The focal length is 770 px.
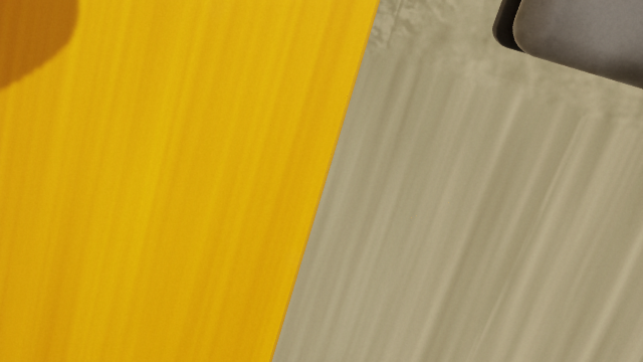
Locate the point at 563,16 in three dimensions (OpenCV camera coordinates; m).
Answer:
(0.324, -0.220, 1.038)

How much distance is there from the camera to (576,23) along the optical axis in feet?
3.414

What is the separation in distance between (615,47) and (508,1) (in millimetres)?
169

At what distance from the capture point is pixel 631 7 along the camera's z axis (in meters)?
1.033

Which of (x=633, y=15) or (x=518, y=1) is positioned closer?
(x=633, y=15)

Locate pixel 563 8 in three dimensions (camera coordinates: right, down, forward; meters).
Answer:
(0.323, -0.230, 1.034)

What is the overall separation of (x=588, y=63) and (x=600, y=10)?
74mm

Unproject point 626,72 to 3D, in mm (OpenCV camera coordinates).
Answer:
(421, -149, 1070)

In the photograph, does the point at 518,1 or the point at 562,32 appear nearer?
the point at 562,32

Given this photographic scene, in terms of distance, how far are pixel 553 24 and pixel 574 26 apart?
2.9 centimetres

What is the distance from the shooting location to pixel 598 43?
3.444 feet

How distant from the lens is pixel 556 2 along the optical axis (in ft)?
3.389

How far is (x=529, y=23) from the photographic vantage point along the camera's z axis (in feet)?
3.459

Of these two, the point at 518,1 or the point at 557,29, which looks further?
the point at 518,1

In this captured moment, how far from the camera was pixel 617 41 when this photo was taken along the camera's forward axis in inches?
41.29

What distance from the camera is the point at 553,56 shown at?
1.070m

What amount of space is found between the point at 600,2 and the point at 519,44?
11.7 cm

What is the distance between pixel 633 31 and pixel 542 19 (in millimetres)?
124

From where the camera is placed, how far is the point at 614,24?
104.1cm

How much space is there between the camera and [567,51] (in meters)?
1.058

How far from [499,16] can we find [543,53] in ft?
0.368
